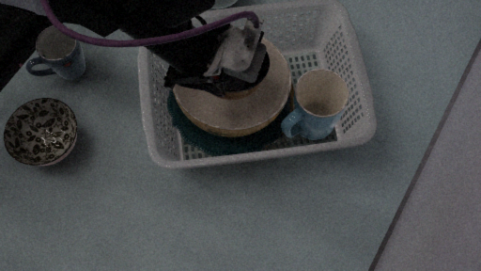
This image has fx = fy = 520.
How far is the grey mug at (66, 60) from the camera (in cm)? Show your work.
True size ≈ 9.6 cm
Edges: (35, 47), (85, 68)
Apparent size = √((85 - 35)² + (68 - 47)²) = 54 px
Distance = focal length · true size / apparent size = 520 · 9.6 / 54 = 92.4 cm
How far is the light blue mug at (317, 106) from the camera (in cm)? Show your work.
True size ≈ 7.8 cm
Edges: (293, 97), (340, 115)
Apparent size = √((340 - 293)² + (115 - 97)²) = 50 px
Distance = focal length · true size / apparent size = 520 · 7.8 / 50 = 81.1 cm
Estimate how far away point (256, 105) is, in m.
0.880
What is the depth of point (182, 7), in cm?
55.5
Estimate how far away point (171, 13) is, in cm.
56.7
